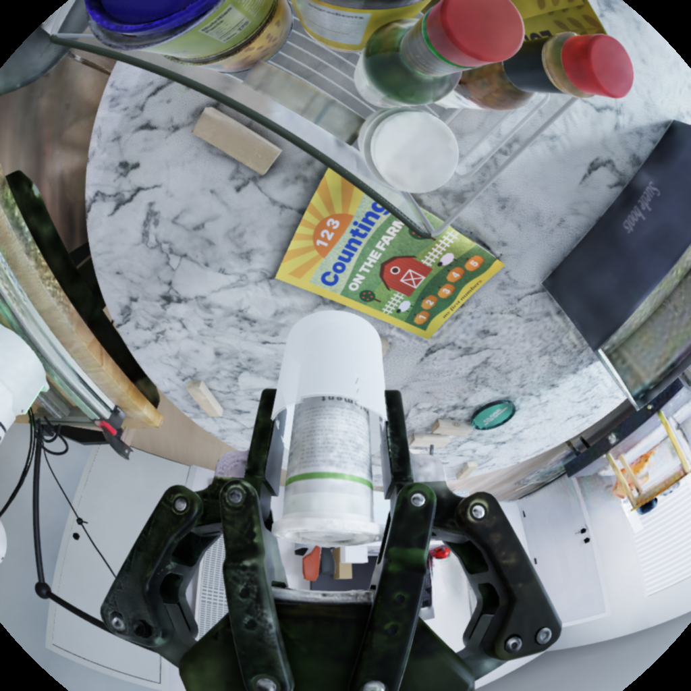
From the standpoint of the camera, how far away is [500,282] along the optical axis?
1.006 ft

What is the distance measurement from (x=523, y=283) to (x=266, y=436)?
32.9cm

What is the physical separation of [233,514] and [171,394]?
0.44m

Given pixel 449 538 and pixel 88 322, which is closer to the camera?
pixel 449 538

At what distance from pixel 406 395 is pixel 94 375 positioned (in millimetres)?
575

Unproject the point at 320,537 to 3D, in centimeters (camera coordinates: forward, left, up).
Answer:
(8.2, 0.8, -6.0)

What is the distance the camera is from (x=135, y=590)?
53mm

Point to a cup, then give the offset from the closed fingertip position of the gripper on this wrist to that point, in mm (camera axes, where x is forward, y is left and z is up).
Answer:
(330, 360), offset (-19, -1, 17)

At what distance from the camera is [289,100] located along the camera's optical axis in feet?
0.55

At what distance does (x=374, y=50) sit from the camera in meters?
0.09

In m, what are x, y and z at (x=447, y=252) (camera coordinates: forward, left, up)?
(0.265, -0.095, 0.087)

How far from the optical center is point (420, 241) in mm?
259

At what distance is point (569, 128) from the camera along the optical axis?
0.592ft

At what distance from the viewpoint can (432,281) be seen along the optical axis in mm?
295

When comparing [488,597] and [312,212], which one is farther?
[312,212]

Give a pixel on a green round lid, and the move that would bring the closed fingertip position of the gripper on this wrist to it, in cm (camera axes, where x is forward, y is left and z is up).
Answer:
[481,418], offset (36.7, -24.4, -10.5)

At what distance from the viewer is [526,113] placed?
7.09 inches

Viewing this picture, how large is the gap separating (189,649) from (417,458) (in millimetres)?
96

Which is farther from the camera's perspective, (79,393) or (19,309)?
(79,393)
